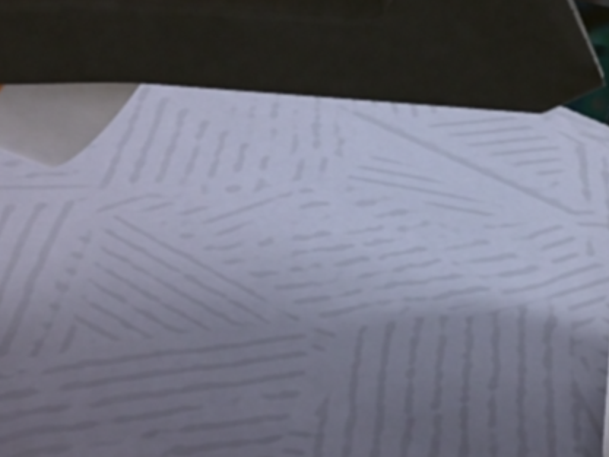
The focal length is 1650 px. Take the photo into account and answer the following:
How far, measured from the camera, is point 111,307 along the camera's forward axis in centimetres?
32.7

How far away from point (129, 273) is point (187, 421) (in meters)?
0.046

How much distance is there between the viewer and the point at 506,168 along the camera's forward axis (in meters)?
0.385

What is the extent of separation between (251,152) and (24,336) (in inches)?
3.28

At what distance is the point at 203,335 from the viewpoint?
12.71 inches

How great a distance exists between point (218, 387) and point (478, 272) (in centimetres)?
6.8

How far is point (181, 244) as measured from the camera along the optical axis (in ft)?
1.139

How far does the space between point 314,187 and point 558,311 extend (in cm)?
6.4

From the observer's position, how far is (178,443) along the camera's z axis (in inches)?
11.68

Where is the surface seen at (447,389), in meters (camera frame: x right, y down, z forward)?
(0.027, 0.031, 0.316)

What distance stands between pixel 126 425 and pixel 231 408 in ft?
0.064

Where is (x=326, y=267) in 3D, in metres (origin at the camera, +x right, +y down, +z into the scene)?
(0.005, 0.008, 0.345)

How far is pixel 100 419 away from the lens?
0.985 feet

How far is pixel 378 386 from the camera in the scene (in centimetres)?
31.5

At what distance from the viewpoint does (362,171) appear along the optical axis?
0.378m

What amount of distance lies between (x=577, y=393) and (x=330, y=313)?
0.052 meters

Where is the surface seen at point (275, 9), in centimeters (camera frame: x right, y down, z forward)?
(-0.3, -2.0, 15.0)

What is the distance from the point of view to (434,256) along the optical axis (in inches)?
13.87
